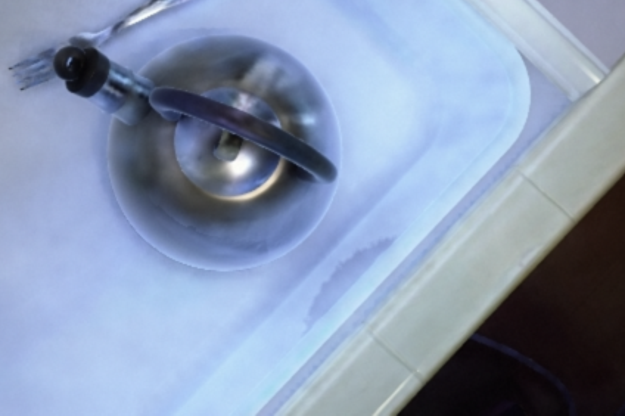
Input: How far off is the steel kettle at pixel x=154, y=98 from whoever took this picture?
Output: 95.3cm
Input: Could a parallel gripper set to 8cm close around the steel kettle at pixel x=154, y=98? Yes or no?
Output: no
